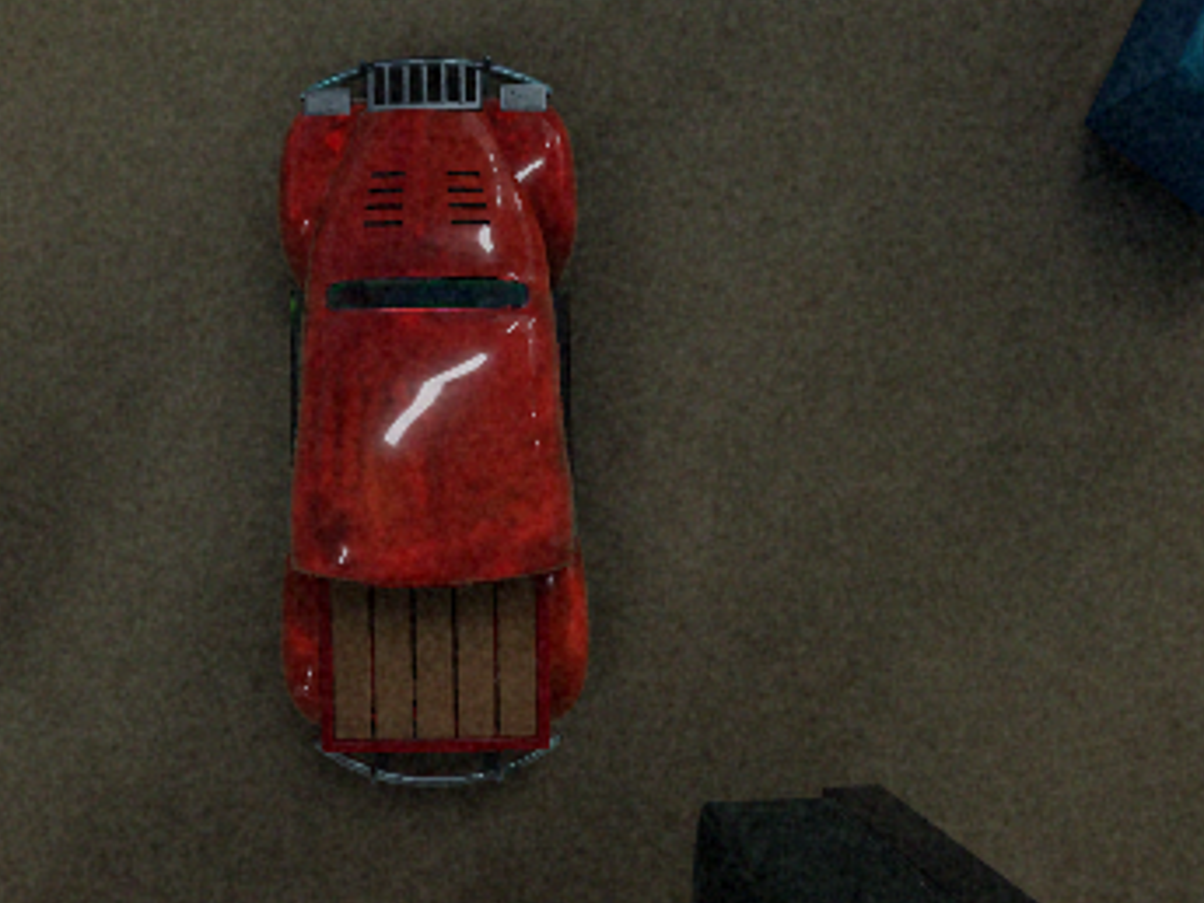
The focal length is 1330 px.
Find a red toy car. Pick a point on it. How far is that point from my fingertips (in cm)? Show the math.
Where the fingertips would meet: pixel (271, 878), depth ≈ 10.8 cm
Red toy car: pixel (400, 449), depth ≈ 18.4 cm
Forward = object depth − fingertip depth = 18.4 − 10.8 = 7.6 cm
Right of the fingertips ≈ 1.0 cm
Down from the fingertips ≈ -3.6 cm
Total distance = √(forward² + right² + down²) = √(7.6² + 1.0² + (-3.6)²) = 8.5 cm
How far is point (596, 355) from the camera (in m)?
0.227
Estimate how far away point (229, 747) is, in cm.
22.5
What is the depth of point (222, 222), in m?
0.229
